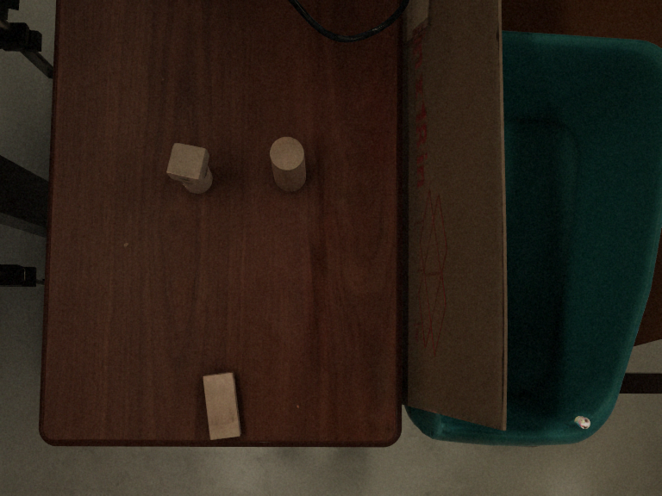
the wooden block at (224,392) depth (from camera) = 0.75 m.
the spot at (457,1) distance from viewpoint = 0.72 m.
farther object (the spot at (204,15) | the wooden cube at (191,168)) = The spot at (204,15).
